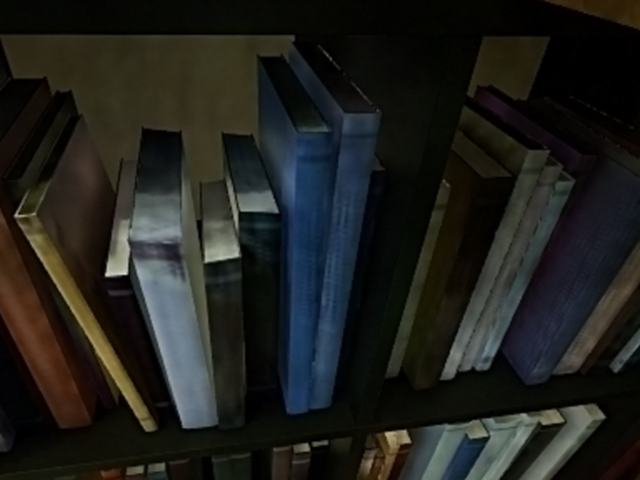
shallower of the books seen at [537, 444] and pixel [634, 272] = pixel [634, 272]
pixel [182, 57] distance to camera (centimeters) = 58.4
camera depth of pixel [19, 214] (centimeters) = 25.3
